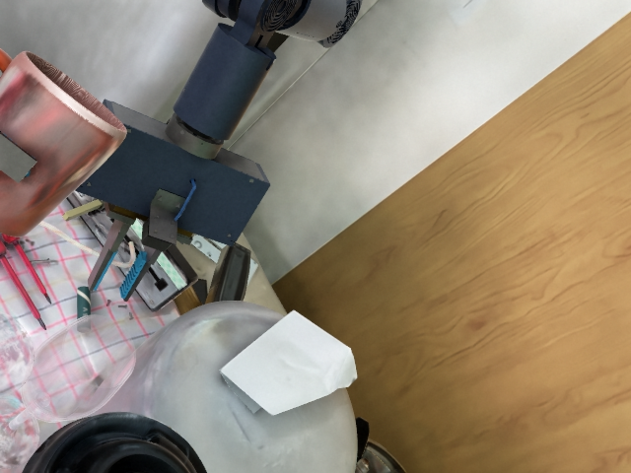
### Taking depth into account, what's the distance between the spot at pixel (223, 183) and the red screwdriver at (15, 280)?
roughly 0.24 meters

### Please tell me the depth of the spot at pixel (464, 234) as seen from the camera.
roughly 1.25 meters

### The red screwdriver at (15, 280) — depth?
roughly 0.83 meters

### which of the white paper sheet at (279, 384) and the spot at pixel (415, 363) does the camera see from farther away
the spot at pixel (415, 363)

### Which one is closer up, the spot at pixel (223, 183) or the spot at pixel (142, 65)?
the spot at pixel (223, 183)

